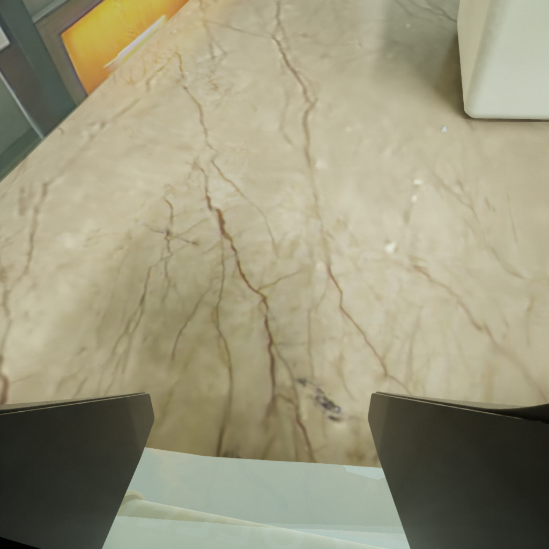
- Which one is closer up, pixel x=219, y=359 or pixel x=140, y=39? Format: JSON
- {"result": "pixel x=219, y=359"}
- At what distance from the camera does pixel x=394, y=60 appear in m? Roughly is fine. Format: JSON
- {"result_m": 0.37}
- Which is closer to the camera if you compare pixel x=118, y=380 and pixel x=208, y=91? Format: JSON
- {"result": "pixel x=118, y=380"}
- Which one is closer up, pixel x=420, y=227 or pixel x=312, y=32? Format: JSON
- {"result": "pixel x=420, y=227"}
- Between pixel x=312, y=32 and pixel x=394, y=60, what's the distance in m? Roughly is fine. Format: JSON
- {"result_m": 0.11}
